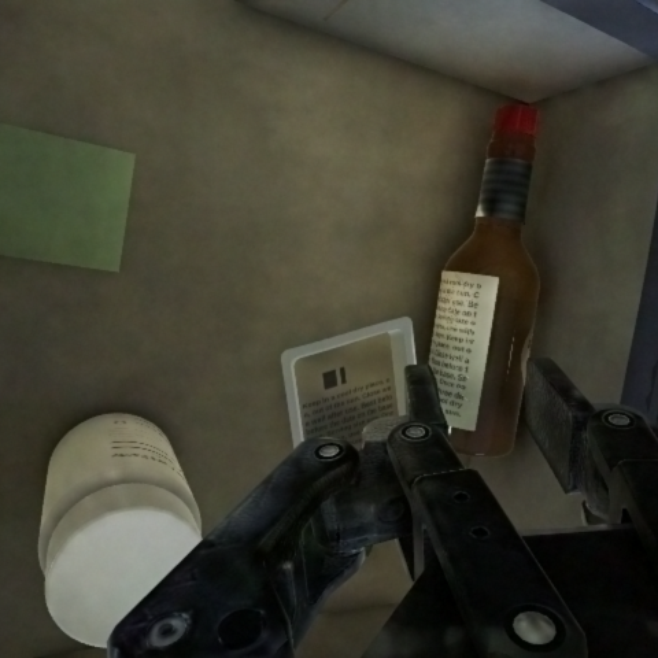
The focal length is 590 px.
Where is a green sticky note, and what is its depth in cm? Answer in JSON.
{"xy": [63, 221], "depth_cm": 24.1}
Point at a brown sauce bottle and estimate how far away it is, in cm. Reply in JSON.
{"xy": [474, 410], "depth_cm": 29.1}
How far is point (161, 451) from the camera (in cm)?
22.8
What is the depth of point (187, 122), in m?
0.258
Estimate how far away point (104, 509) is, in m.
0.175
